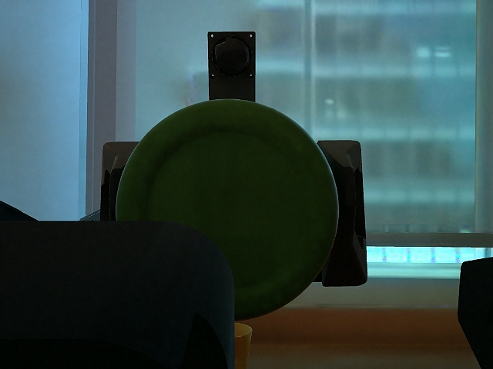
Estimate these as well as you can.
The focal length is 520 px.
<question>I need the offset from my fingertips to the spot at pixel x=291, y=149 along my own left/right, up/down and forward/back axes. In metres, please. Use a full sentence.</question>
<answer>Seen from the gripper's frame, the fingertips reach the spot at pixel x=291, y=149 by moving 0.010 m to the right, 0.032 m up and 0.005 m forward.</answer>
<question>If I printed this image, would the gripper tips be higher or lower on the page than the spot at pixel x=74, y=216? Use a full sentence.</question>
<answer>The gripper tips are lower in the image.</answer>
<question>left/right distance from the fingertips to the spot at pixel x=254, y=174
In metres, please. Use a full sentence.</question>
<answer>Relative to the jaws, the side-to-side position of the spot at pixel x=254, y=174 is 0.002 m to the right.</answer>
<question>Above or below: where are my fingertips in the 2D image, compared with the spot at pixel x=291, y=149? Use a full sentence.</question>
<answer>In the 2D image, the fingertips are below the spot at pixel x=291, y=149.</answer>
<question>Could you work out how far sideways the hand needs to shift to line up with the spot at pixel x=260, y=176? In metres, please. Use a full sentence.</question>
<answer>To line the gripper up with the spot at pixel x=260, y=176, it needs to move 0.003 m to the right.</answer>
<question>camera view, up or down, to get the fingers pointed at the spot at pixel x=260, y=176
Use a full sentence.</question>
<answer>To aim directly at the spot at pixel x=260, y=176, the end effector must shift, in its own camera frame, up.</answer>
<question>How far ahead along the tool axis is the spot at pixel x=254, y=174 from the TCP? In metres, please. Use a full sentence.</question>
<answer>The remaining forward travel before the fingers are even with the spot at pixel x=254, y=174 is 0.005 m.</answer>
